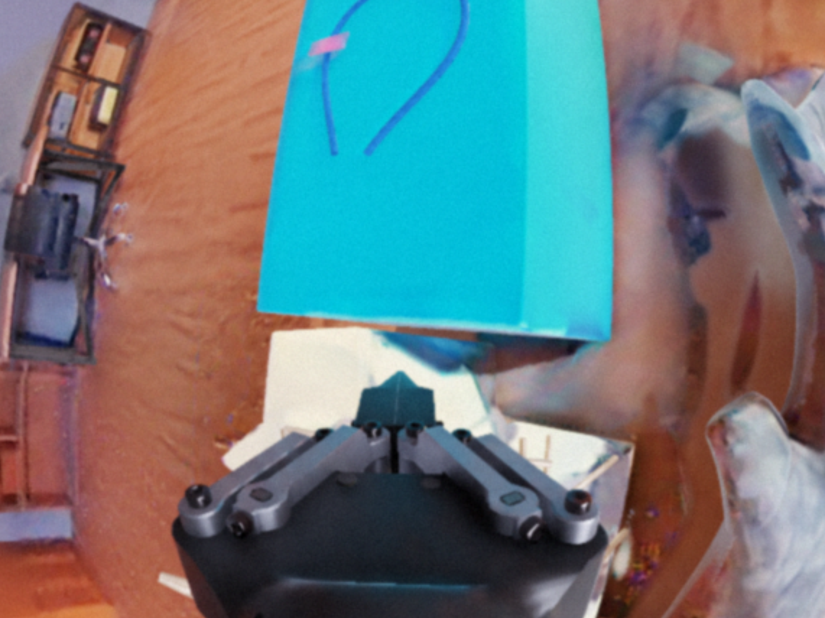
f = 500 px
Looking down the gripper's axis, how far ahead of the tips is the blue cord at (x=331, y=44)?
19.0 cm.

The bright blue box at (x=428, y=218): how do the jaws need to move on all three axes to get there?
1.3 cm to the right; 5.7 cm up; 8.4 cm forward.

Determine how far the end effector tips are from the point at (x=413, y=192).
12.0 cm.

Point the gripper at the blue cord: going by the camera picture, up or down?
Up.

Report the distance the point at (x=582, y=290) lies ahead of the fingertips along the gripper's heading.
10.5 cm.

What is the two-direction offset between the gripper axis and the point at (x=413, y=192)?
0.5 cm to the right; 7.1 cm up.

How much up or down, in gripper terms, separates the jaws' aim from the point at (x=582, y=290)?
1.1 cm up.

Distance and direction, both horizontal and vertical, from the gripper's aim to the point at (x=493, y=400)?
7.0 cm to the right; 9.8 cm down.

